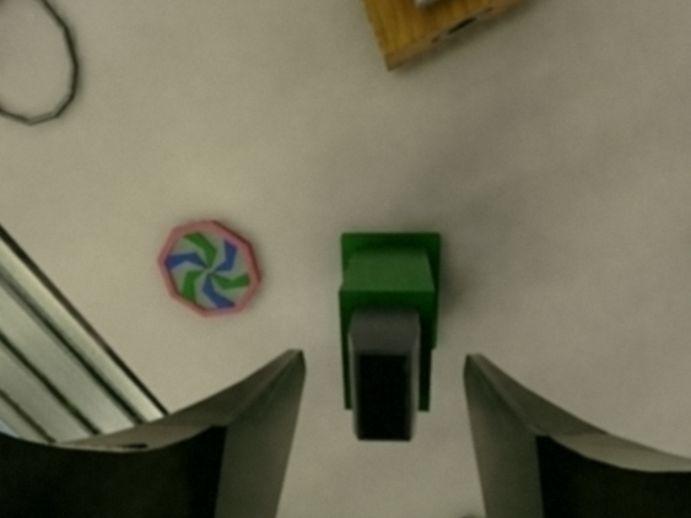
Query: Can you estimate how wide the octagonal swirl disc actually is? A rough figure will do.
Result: 0.05 meters
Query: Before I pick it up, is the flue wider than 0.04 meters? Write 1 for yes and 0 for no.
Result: 0
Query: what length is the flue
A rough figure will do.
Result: 0.04 meters
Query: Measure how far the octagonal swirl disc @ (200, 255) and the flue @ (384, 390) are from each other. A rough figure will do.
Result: 0.11 meters
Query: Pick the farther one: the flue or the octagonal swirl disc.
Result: The octagonal swirl disc
